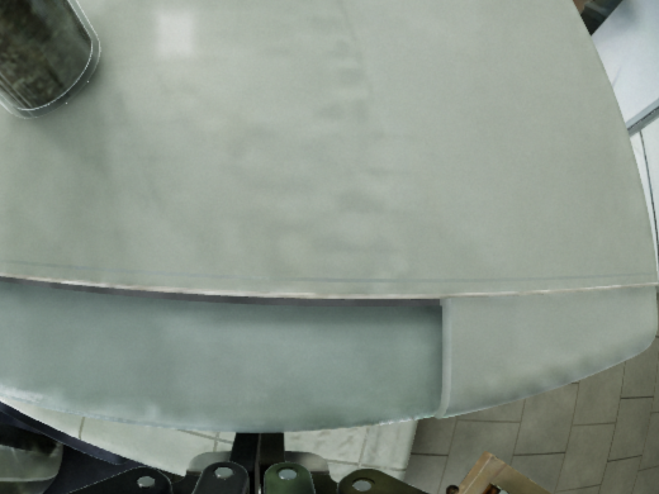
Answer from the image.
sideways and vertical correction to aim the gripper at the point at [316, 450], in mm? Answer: 43mm to the right, 164mm down
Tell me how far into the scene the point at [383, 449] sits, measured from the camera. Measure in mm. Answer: 351mm
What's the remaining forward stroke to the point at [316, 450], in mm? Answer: 225mm
